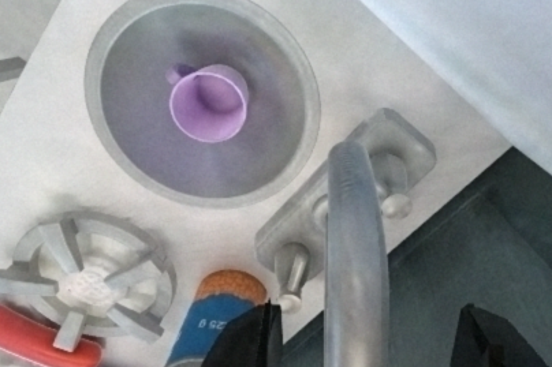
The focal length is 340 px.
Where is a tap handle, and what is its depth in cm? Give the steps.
Pixel: (288, 281)
Edges: (293, 241), (293, 313)
Apparent span = 313 - 241 = 72 px
Physical span ≈ 4.9 cm
Distance from the camera = focal length × physical span / apparent span = 340 × 4.9 / 72 = 23.1 cm
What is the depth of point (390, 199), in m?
0.19
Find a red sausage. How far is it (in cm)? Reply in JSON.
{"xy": [21, 337], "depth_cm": 29.3}
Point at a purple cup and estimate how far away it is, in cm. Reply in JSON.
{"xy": [202, 116], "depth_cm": 27.6}
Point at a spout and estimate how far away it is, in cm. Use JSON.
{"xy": [345, 363], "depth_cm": 9.9}
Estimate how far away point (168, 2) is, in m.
0.21
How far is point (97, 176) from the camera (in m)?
0.26
